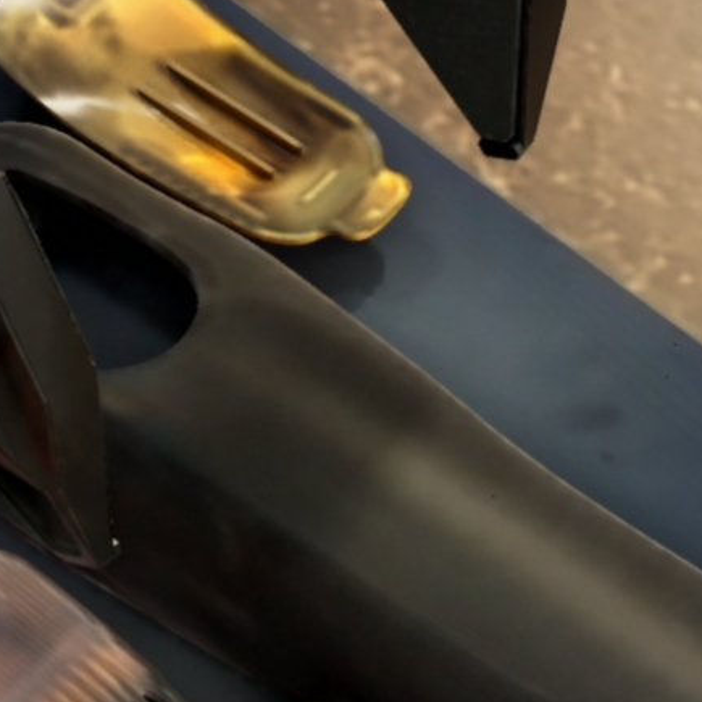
the surface at <265, 183> compared to the surface at <44, 326>, nearer: the surface at <44, 326>
distance from camera to the surface at <696, 596>: 46.7 cm
the surface at <286, 265> range from camera: 50.9 cm
